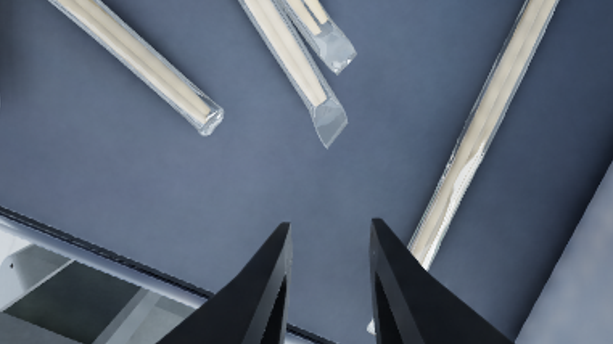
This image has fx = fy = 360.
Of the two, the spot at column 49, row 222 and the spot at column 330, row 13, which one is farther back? the spot at column 49, row 222
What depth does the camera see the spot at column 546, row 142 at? 17.7 centimetres
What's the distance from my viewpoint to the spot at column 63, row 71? 17.7 centimetres
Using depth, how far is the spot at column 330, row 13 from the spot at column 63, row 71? 13.0 centimetres
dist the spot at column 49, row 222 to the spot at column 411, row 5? 20.8 centimetres
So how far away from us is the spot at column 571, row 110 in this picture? 17.3 centimetres
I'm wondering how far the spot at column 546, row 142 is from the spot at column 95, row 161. 22.6 centimetres
